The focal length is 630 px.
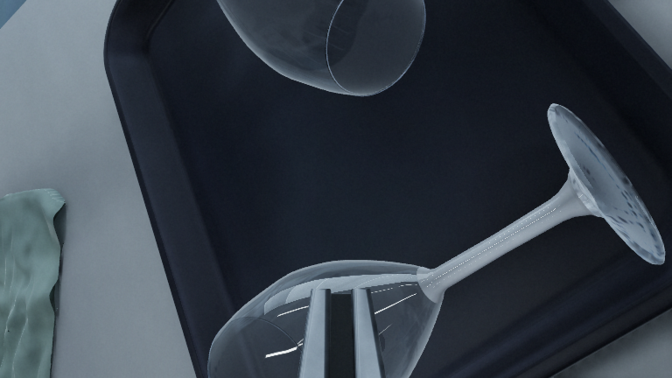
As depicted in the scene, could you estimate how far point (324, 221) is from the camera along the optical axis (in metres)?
0.360

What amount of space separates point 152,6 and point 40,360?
1.102 feet

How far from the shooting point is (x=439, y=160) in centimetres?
31.2

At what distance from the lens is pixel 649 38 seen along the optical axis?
0.255 meters

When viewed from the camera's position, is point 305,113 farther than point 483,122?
Yes

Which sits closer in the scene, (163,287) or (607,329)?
(607,329)

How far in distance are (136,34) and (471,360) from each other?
1.252 feet

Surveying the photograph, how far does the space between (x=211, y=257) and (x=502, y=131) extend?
8.62 inches

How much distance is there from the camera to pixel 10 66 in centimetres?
72.8

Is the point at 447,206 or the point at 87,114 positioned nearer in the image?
the point at 447,206

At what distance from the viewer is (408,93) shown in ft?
1.084

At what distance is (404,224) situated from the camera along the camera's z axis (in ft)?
1.055

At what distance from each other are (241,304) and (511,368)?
7.76 inches

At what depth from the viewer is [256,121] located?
0.411 meters

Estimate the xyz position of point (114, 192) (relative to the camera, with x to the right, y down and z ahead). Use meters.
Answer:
(-0.188, 0.003, 0.532)

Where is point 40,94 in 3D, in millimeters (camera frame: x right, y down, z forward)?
(-311, -100, 661)

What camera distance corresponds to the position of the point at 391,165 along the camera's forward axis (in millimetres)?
332
